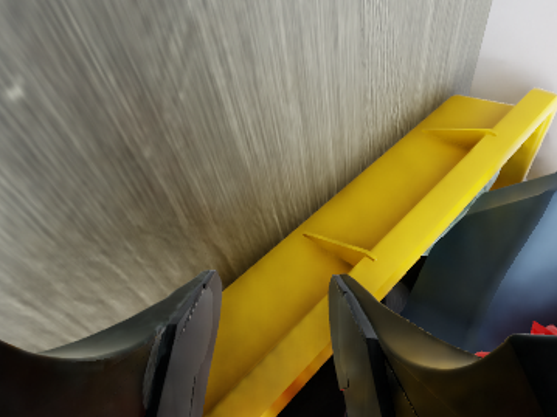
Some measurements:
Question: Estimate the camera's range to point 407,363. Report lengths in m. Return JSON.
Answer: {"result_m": 0.063}

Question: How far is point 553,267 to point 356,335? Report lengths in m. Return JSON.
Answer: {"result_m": 0.160}

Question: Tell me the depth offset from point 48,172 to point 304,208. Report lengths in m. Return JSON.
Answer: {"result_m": 0.109}

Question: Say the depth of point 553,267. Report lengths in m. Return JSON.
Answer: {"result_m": 0.200}

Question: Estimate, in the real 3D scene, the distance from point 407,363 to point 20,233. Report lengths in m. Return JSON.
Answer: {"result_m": 0.107}

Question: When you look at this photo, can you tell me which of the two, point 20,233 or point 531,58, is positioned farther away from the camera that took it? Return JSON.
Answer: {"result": "point 531,58"}

